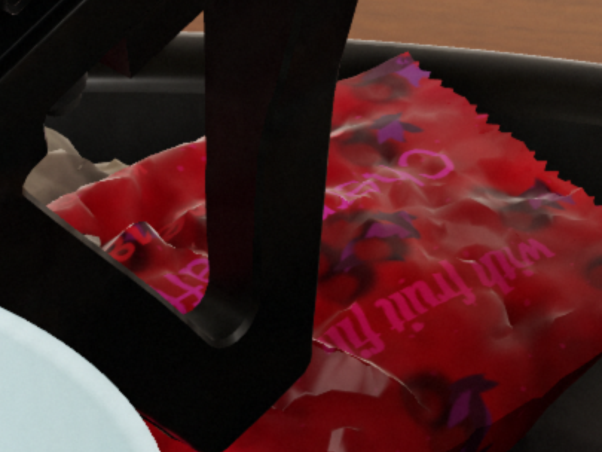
- What's the 3D distance point [480, 433] to point [523, 106]? Answer in centimetres. Just the number.
= 6.2
- What is the distance between the camera and point [156, 26]? Answer in centimetres. Just the number.
= 51.1
- Estimate how far from the lens point [136, 198] is. Answer in centimetres. Just the number.
= 61.4
- distance camera point [500, 36]
Answer in centimetres. Just the number.
= 71.8
- What distance separates point [31, 269] from the camera? Answer in centimetres. Just the number.
= 52.1
- Looking at this photo, what's the depth of point [408, 363]? Answer in centimetres. Just the number.
= 59.8
- Compute the depth of point [523, 106] in camera coordinates. Answer in centimetres. Just the number.
= 64.9
- please estimate depth for point [480, 433]
Answer in centimetres. Just the number.
= 59.8
